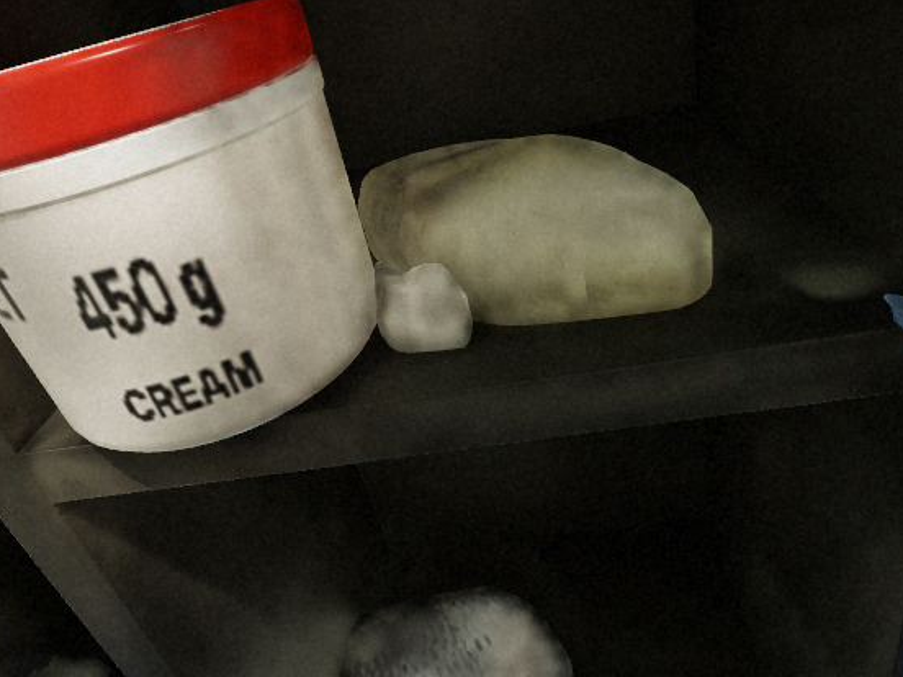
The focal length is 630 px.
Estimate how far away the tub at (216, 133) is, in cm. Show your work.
Real span: about 8.8 cm
Edge pixels: (98, 44), (208, 442)
Span in the image = sqrt((208 - 98)^2 + (442 - 44)^2) = 413 px
Depth = focal length * real span / span in the image = 630 * 8.8 / 413 = 13.4 cm
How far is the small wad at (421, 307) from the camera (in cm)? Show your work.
Real span: about 2.5 cm
Edge pixels: (378, 307), (469, 307)
Span in the image = 469 - 378 = 91 px
Depth = focal length * real span / span in the image = 630 * 2.5 / 91 = 17.3 cm
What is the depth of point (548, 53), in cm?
30.4
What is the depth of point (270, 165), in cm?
13.7
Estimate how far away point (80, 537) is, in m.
0.186
